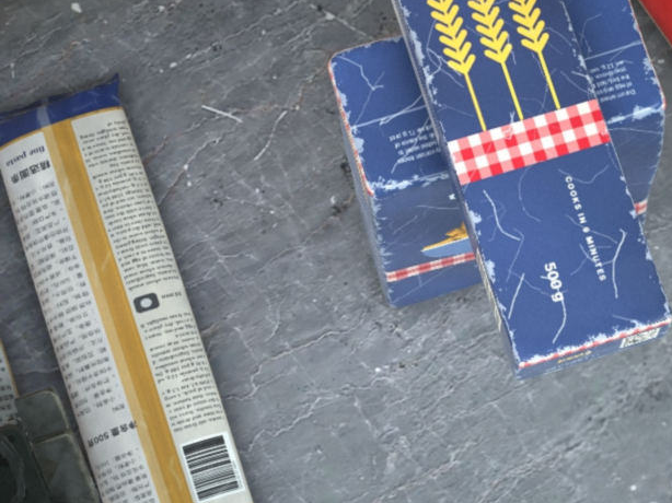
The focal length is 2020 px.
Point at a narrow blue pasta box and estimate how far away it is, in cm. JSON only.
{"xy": [593, 272], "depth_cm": 83.8}
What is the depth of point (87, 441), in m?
1.04
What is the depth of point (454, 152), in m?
0.85
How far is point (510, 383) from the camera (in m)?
1.06
